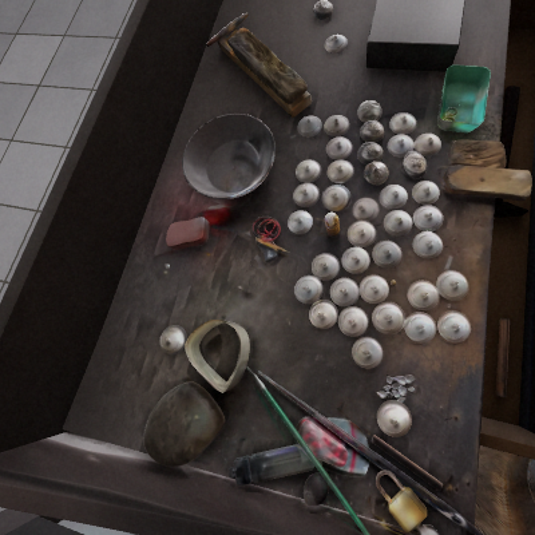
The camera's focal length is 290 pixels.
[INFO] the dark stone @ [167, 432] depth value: 26.1 centimetres
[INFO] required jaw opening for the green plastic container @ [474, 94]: 4.9 centimetres
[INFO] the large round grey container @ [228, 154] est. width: 11.0 centimetres
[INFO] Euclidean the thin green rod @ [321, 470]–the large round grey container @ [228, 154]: 34.8 centimetres
